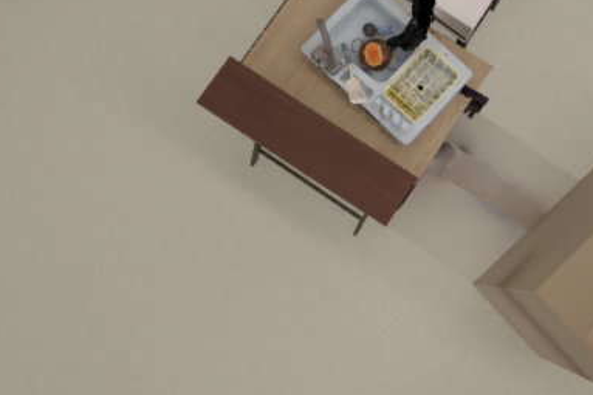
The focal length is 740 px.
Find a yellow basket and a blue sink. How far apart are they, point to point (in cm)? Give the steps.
Yellow basket: at (395, 104), depth ≈ 196.5 cm
Blue sink: at (361, 10), depth ≈ 206.5 cm
Gap across the image ≈ 28.6 cm
Depth gap = 206.5 − 196.5 = 10.0 cm
Distance = √(gap across the image² + depth gap²) = √(28.6² + 10.0²) = 30.3 cm
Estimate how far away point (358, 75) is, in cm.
197.7
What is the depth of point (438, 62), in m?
2.029
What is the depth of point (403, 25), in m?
2.015
